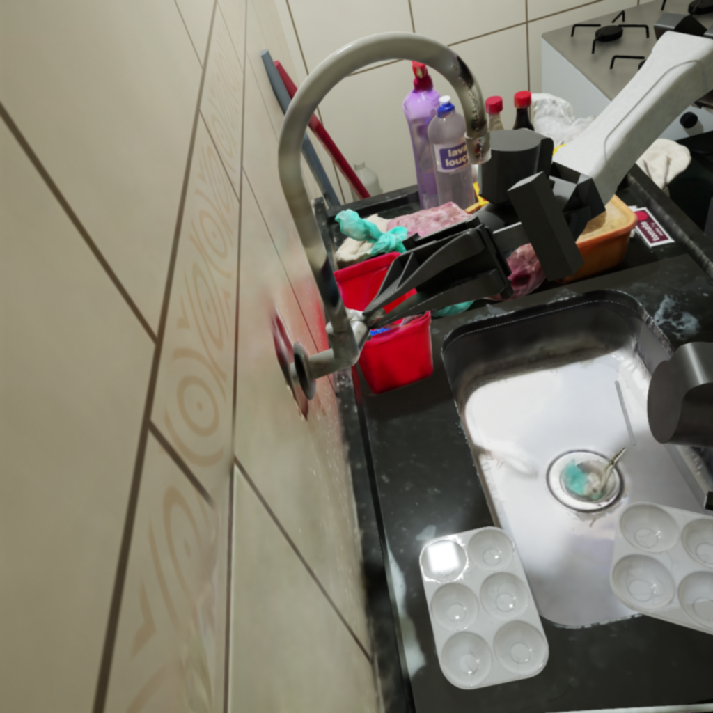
The silver wall tap at (x=342, y=331) sits 51.4 centimetres from the camera.
The sink drain strainer at (x=568, y=473) sits 86.3 centimetres from the camera.
The spot at (x=518, y=154) sits 55.0 centimetres from the camera.
The white egg tray at (x=478, y=629) sits 58.8 centimetres from the camera.
The steel sink at (x=464, y=355) sits 96.2 centimetres from the camera.
The green knotted bag at (x=356, y=223) sits 88.0 centimetres from the camera.
The z-distance from the camera to the spot at (x=562, y=101) is 107.5 centimetres.
